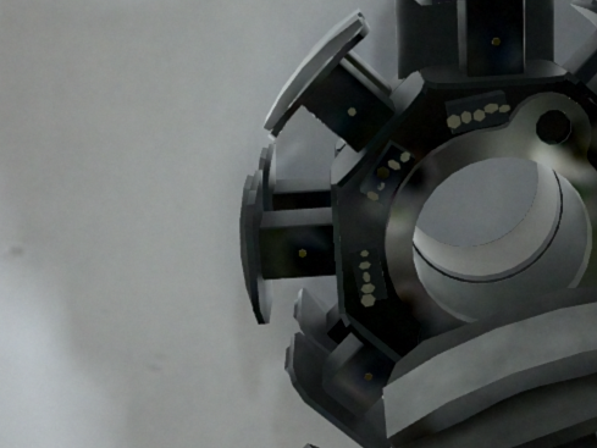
Looking through the camera, the surface at (332, 220) is about 15.2 cm away.
The depth of the surface at (418, 156) is 15.3 cm.
As for the surface at (438, 20) and the surface at (559, 331), the farther away is the surface at (438, 20).
The surface at (396, 204) appears at a camera distance of 15.3 cm.
From the surface at (396, 204) to the surface at (438, 20) it is 3.6 cm.
Going straight from the surface at (485, 75) to the surface at (418, 156) covers 1.7 cm.
The distance between the lens and the surface at (421, 330) is 16.0 cm.
Seen from the camera, the surface at (485, 75) lies at a depth of 14.8 cm.
